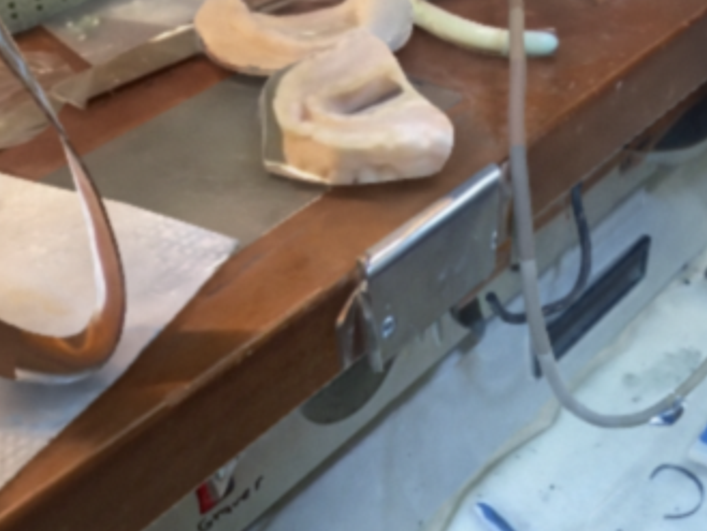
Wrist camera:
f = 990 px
Operator: I'd like the distance from the camera to the metal bracket located at [433, 256]. Give it in centimeters. Number only.
Robot: 31.2
Operator: Report the depth value at the dental model located at [340, 95]. Give it in centimeters. Number only.
Robot: 33.6
Operator: Range to the spot at [78, 398] (centimeters)? Number only.
Robot: 25.3
Operator: Could you work out the distance between the metal bracket located at [433, 256] and the dental model located at [340, 95] (centimeters)? Number only.
Robot: 6.5
Operator: Of the spot at [396, 267] and the spot at [323, 7], which one is farther from the camera?
Robot: spot at [323, 7]
